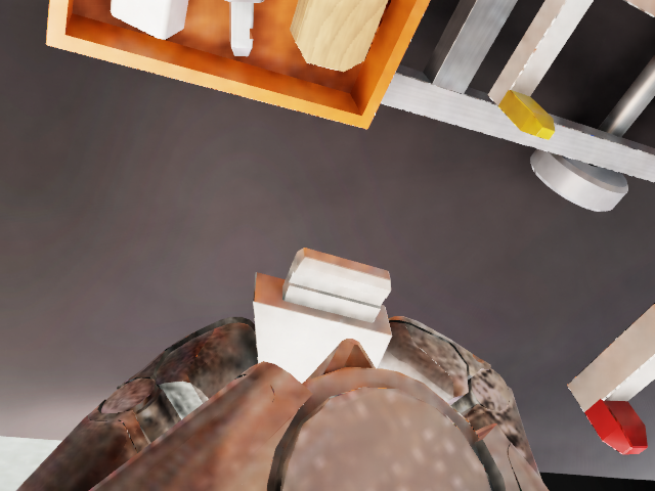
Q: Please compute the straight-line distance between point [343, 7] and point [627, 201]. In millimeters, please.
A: around 235 mm
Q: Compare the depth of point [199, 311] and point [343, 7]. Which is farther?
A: point [199, 311]
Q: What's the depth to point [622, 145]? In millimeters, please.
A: around 228 mm
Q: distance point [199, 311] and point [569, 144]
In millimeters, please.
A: around 199 mm
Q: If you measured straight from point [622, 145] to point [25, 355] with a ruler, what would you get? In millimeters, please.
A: around 308 mm
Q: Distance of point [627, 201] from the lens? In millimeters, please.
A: around 309 mm
